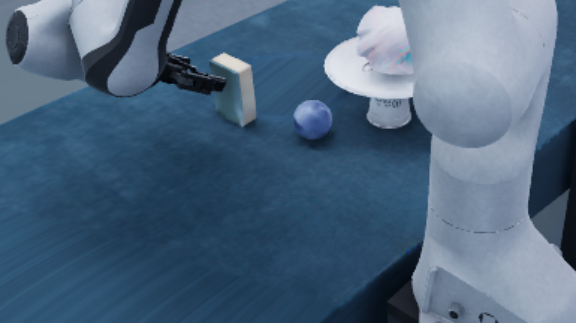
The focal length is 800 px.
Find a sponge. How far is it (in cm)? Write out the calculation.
Position in the image: (235, 108)
Edges: (228, 55), (238, 123)
Span in pixels = sqrt((238 - 228)^2 + (123 - 55)^2) = 69 px
Actual span: about 11.5 cm
Distance from the camera = focal length * actual span / span in pixels = 800 * 11.5 / 69 = 133.3 cm
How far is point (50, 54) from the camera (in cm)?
100.7
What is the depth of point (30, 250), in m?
1.086
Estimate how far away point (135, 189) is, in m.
1.192
